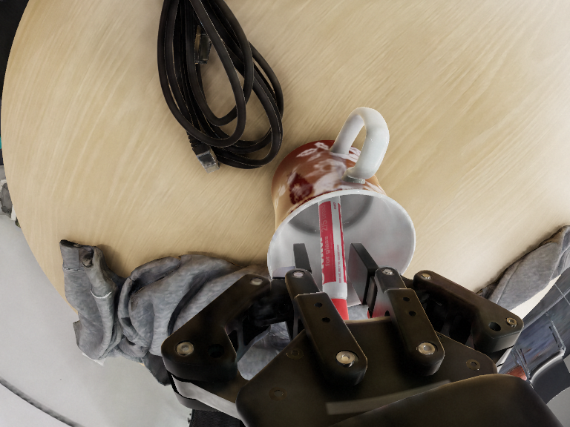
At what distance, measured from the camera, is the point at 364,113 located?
0.14 meters

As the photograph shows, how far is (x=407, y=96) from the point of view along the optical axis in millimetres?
194

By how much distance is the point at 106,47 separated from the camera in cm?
16.4

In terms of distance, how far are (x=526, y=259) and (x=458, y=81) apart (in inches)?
10.80

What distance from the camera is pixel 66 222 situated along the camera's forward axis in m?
0.25

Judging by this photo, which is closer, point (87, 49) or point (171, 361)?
point (171, 361)

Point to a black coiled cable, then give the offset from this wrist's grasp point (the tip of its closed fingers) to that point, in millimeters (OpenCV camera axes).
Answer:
(178,34), offset (-100, -153, -13)

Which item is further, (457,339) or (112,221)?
(112,221)

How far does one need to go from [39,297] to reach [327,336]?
150.8 cm

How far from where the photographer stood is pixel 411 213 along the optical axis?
254 millimetres

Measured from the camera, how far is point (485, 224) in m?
0.26

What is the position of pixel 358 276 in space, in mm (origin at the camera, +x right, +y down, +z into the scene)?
(41, 34, 145)

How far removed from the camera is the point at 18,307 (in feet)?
2.59

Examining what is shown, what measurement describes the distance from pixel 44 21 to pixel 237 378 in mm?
315

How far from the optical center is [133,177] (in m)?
0.23

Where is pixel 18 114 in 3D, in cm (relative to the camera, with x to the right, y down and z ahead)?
(-28.5, -10.6, 18.1)

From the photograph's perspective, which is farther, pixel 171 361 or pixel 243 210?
pixel 243 210

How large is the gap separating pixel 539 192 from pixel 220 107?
37.7 centimetres
